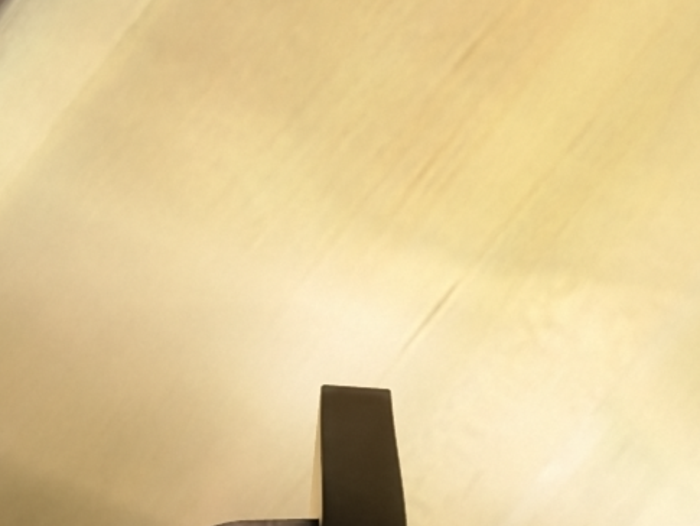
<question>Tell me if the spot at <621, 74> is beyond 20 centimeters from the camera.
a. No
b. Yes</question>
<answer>b. Yes</answer>
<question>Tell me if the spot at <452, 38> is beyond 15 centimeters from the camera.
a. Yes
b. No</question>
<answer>a. Yes</answer>
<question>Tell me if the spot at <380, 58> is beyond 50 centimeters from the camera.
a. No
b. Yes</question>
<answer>a. No</answer>
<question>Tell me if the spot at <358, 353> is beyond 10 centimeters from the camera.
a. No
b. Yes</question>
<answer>b. Yes</answer>
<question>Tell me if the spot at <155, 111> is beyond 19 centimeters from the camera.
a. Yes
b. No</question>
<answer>a. Yes</answer>
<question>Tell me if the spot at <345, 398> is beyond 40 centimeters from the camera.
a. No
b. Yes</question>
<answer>a. No</answer>
